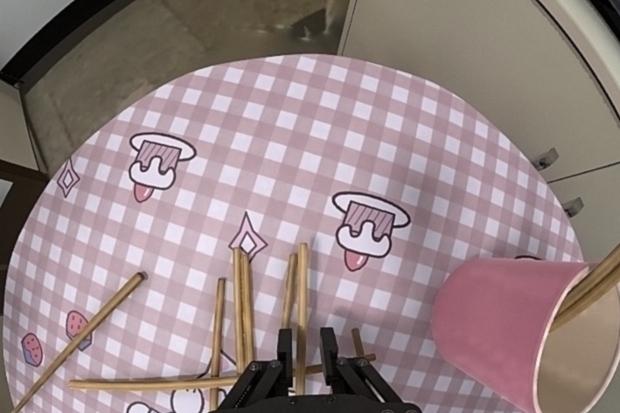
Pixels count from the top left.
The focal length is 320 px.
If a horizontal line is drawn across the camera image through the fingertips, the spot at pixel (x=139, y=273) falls above it.
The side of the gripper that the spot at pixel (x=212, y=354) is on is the left.
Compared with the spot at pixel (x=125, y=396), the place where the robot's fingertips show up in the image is higher.
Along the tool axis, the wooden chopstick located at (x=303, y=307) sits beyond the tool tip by 1.0 centimeters.
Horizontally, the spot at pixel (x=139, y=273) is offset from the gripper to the left.
